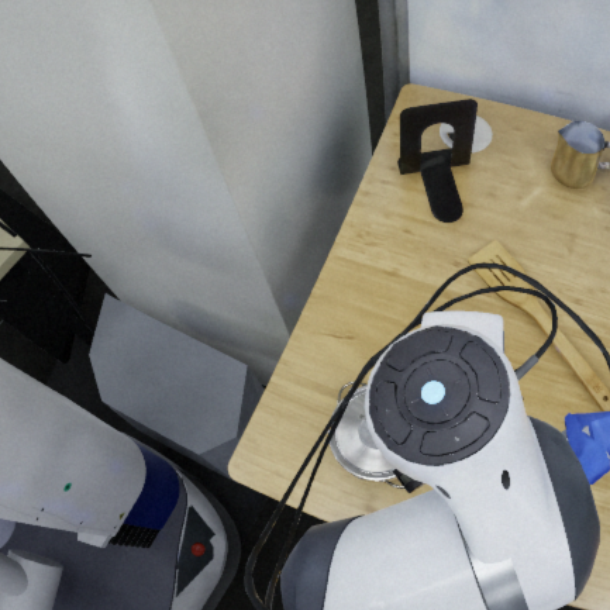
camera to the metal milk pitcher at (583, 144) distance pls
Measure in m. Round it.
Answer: 0.83
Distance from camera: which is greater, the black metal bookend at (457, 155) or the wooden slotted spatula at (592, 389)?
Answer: black metal bookend
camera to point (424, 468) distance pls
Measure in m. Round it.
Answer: 0.25
